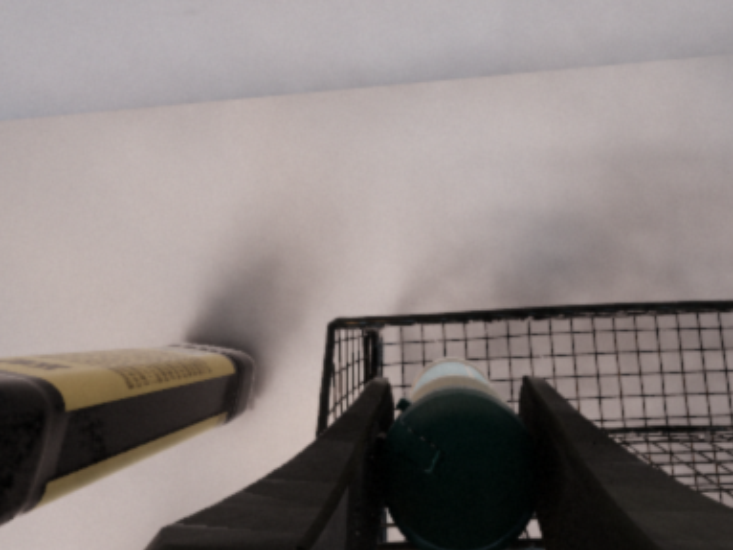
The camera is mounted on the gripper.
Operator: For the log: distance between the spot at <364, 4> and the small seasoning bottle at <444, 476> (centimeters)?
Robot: roughly 25.2 centimeters
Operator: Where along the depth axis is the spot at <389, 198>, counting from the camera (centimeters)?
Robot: roughly 30.2 centimeters
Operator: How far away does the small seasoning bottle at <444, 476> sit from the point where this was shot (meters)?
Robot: roughly 0.087 meters
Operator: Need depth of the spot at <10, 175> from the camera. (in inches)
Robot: roughly 14.4 inches
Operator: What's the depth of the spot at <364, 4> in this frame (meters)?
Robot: roughly 0.235 meters
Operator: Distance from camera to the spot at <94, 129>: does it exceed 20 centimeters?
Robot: yes
